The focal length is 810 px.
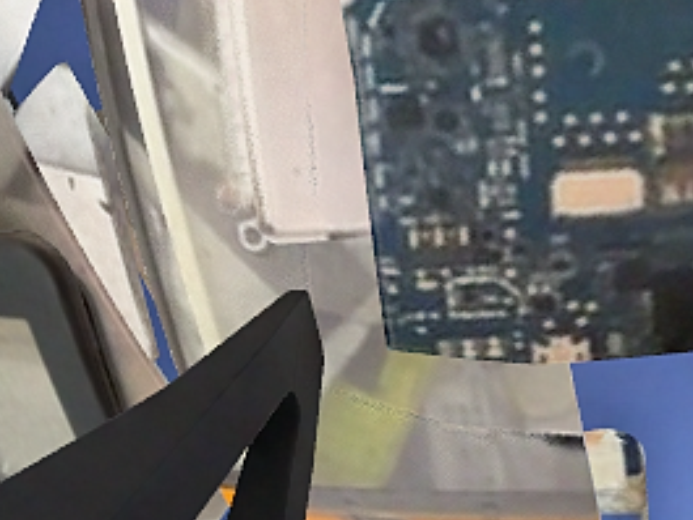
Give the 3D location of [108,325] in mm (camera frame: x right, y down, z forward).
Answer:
(-44, 13, 147)

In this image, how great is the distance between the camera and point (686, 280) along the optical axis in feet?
0.33

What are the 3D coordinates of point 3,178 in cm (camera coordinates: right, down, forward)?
(-6.4, -1.3, 14.0)

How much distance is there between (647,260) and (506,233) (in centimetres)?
1.9

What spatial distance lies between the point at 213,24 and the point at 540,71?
0.157ft

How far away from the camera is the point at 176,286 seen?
0.14 metres

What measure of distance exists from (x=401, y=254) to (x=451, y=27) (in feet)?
0.10

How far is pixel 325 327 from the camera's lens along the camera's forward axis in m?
0.12

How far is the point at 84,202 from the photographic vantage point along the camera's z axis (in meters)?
0.15

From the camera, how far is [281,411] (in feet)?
0.36

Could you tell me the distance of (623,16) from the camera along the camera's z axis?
0.293 feet

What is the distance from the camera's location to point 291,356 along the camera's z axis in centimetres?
10.8

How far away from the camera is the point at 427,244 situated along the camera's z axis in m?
0.10

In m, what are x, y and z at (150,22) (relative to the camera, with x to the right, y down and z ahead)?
(-0.030, -0.034, 0.116)

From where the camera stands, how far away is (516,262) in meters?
0.10
